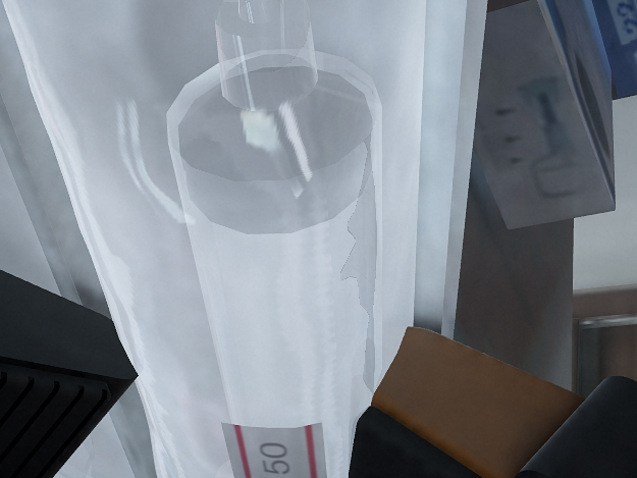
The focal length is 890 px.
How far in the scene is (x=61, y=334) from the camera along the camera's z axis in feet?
0.372

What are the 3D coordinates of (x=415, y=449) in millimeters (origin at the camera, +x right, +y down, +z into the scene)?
(12, 25, 108)

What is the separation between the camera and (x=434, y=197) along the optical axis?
11.0 cm

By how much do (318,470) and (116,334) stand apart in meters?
0.033

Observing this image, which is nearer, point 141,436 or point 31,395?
point 31,395

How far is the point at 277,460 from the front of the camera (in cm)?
11.0

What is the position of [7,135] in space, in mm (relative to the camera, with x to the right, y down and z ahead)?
(-38, -13, 109)

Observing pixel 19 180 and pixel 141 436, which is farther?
pixel 141 436

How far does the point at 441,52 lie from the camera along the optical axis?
95mm

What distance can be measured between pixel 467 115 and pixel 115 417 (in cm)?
8.0

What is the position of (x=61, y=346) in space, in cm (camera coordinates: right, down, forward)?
(-3.2, 1.3, 11.2)

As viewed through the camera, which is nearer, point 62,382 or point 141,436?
point 62,382

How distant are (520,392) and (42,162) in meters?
0.067

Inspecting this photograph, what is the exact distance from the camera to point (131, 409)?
151mm

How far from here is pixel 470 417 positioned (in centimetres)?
11.0

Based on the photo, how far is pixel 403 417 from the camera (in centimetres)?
11.1

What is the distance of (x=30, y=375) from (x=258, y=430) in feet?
0.091

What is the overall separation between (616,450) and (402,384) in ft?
0.089

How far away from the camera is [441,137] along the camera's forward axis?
10.3cm

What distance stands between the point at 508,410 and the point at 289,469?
2.8 cm

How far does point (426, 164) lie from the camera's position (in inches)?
4.20
